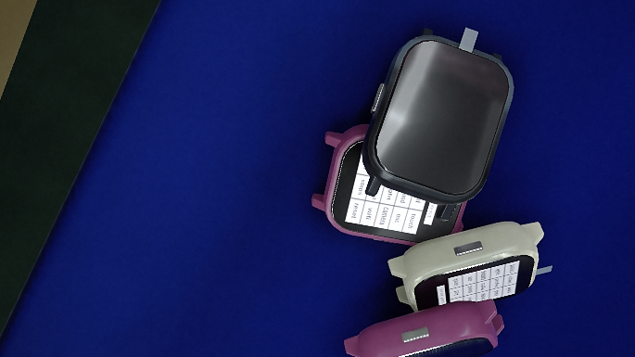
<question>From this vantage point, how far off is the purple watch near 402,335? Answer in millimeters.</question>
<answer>~191mm.</answer>
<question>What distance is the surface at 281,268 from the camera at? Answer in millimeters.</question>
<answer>~217mm.</answer>
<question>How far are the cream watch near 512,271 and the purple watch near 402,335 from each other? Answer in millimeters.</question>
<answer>~45mm.</answer>
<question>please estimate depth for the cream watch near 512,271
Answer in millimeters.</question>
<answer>~187mm.</answer>
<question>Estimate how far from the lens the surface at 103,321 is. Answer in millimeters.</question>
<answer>~227mm.</answer>
